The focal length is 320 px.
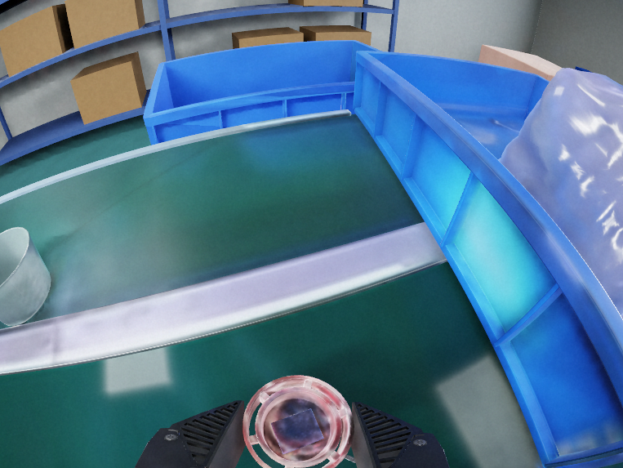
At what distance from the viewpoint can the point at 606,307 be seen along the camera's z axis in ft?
0.365

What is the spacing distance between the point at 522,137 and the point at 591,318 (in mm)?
149

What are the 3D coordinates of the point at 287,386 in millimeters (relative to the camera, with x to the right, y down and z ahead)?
(-14, 85, 164)

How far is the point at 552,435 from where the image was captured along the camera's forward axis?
0.475 ft

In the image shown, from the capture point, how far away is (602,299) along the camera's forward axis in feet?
0.377

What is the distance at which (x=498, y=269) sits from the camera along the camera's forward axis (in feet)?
0.712

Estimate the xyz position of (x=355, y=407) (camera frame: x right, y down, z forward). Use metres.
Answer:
(0.022, 0.087, 0.143)

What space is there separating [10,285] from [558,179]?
0.441m

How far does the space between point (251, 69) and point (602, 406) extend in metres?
0.934

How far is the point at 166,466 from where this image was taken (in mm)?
82

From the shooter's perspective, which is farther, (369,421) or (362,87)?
(362,87)

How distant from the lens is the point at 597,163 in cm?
14.6

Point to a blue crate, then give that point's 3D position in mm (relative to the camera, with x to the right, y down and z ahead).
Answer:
[501, 240], at (143, 5, 210)

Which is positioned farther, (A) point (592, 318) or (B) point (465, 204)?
(B) point (465, 204)

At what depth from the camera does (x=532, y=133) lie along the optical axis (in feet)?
0.599

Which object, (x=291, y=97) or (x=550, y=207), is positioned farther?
(x=291, y=97)

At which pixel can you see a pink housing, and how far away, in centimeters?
[285,415], 15.2 centimeters

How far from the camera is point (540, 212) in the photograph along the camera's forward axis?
0.536 ft

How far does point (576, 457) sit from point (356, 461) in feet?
0.461
